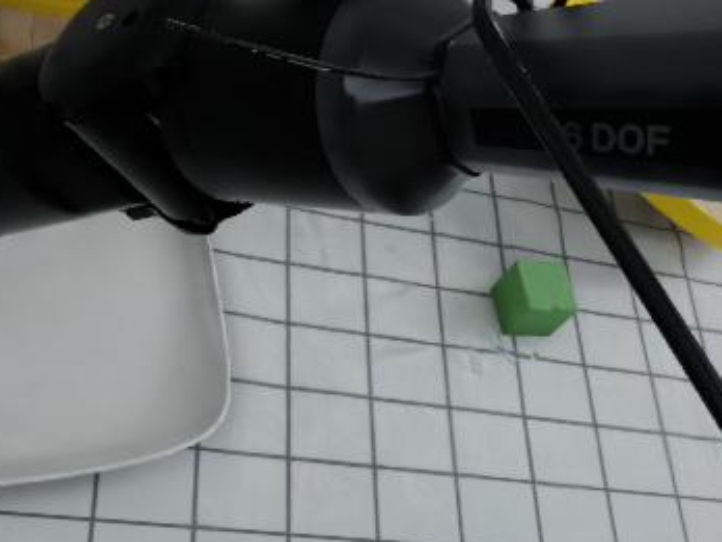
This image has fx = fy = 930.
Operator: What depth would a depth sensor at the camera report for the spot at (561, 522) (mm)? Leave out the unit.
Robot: 514
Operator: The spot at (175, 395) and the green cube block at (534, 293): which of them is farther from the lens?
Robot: green cube block at (534, 293)
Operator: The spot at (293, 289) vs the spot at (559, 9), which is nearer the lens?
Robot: spot at (559, 9)
